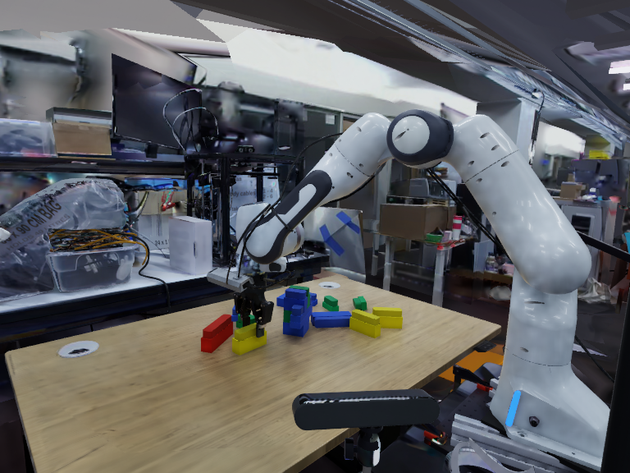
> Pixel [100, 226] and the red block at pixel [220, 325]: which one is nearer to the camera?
the red block at pixel [220, 325]
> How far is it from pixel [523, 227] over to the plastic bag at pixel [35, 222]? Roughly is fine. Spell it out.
fifty-two inches
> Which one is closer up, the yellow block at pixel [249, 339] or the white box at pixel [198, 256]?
the yellow block
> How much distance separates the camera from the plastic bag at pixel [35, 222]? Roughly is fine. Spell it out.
forty-five inches
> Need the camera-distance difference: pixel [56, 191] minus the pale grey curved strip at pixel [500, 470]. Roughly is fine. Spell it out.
thirty inches
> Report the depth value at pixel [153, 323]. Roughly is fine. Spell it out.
forty-five inches
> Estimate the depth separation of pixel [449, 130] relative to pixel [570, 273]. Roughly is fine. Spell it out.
four inches
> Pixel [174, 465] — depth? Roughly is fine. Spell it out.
twenty-four inches
